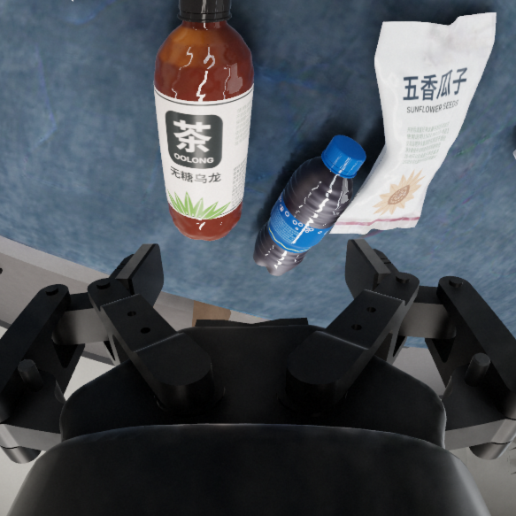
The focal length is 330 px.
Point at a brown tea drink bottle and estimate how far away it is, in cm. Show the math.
Location: (205, 173)
Opposite edges: (158, 130), (249, 130)
Span in pixels = 249 - 158 = 91 px
Real span ≈ 6.2 cm
Distance from the camera = focal length * real span / span in pixels = 330 * 6.2 / 91 = 22.5 cm
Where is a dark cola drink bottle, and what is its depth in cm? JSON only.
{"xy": [314, 185], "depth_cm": 25.7}
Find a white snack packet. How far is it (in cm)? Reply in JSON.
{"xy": [430, 103], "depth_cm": 19.4}
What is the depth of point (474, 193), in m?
0.304
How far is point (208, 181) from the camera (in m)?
0.232
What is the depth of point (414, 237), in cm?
36.5
